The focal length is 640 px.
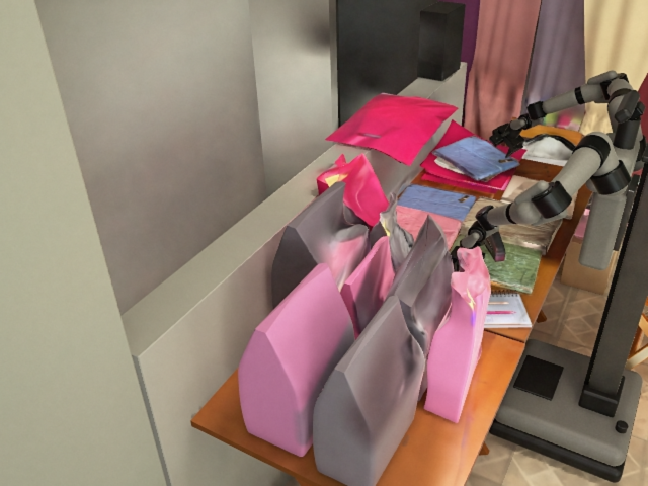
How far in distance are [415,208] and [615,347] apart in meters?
0.87

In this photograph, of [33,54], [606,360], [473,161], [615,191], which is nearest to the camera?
[33,54]

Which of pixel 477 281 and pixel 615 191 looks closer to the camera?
pixel 477 281

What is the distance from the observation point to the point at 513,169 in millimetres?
2781

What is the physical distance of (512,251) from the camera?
2.24 m

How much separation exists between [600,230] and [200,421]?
133.8 centimetres

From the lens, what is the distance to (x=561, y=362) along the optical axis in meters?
2.60

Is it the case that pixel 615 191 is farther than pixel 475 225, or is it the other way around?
pixel 475 225

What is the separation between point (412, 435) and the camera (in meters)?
1.62

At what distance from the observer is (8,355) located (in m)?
1.14

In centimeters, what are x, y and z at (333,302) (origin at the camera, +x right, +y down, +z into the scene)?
(2.4, 14.7, 158.5)

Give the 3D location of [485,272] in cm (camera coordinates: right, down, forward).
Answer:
(41.3, 7.6, 163.4)

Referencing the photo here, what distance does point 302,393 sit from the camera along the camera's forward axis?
57.83 inches

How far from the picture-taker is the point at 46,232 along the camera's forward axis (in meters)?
1.14

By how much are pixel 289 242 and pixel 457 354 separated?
0.54 m

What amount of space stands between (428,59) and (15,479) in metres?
2.26

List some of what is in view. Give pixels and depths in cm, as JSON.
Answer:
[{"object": "grey filled bag", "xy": [385, 349], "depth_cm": 143.0}, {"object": "pink filled bag", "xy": [453, 367], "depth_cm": 158.7}, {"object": "blue folded shirt", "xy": [481, 166], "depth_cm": 272.3}, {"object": "black loudspeaker", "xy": [447, 23], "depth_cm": 266.9}]

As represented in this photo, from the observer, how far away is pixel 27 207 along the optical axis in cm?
109.4
